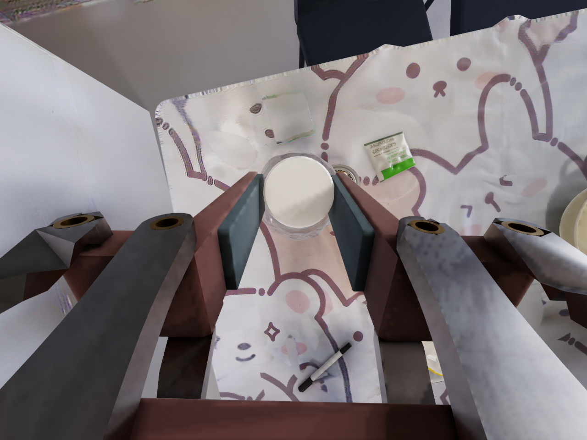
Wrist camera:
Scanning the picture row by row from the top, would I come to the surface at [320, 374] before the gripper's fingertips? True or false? False.
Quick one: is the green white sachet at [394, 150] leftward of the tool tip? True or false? False
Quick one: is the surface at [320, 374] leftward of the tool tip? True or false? False
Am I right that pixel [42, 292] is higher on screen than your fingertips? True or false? False.
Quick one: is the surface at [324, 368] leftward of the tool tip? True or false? False
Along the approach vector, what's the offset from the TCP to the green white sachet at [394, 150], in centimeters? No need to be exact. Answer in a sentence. Ignoring sideways offset, the green white sachet at [394, 150] is ahead of the fingertips along the gripper's pointing direction by 29 centimeters.
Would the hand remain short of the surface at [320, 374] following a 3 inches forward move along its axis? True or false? True
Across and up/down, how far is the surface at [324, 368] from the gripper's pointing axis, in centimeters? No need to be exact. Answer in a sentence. The in-plane displacement from the gripper axis to the surface at [324, 368] amounts to 6 centimeters to the right and 40 centimeters down.
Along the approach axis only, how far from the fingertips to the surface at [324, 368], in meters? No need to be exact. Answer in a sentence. The approach depth from the fingertips to the surface at [324, 368] is about 0.15 meters.
